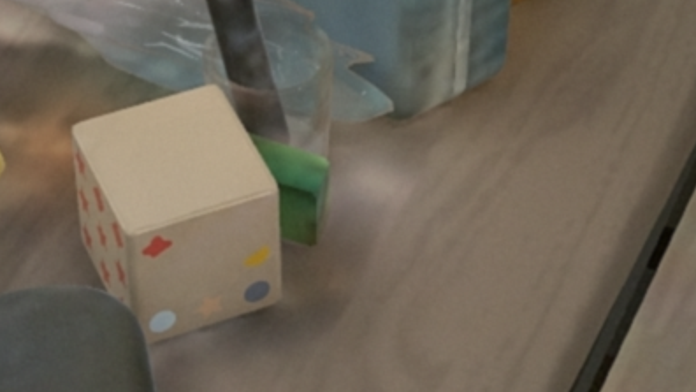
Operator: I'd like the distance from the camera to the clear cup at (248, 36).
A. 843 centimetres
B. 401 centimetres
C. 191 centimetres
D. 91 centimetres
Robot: D. 91 centimetres
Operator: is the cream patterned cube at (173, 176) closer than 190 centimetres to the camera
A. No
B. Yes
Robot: B. Yes
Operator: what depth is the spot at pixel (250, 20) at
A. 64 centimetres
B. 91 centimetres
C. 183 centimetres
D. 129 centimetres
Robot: B. 91 centimetres
